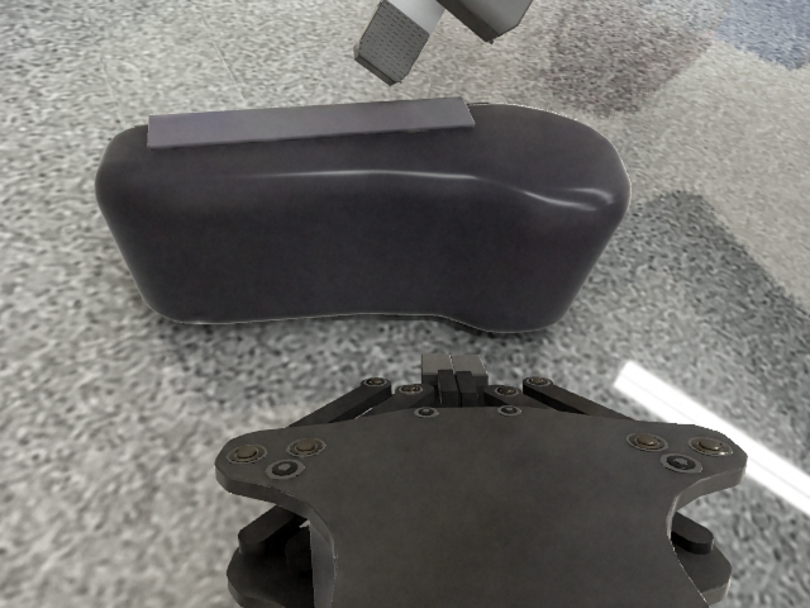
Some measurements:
[INFO] the black rounded block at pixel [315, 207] from gripper fingertips: 6.3 cm
[INFO] the spot at pixel [673, 143] camera depth: 31.9 cm
[INFO] planar fingertip move to the spot at pixel [805, 433]: 14.4 cm to the right; 4.1 cm down
[INFO] range to the spot at pixel [311, 143] from gripper tips: 8.0 cm
[INFO] sideways alignment to the spot at pixel [673, 143]: 14.2 cm to the right
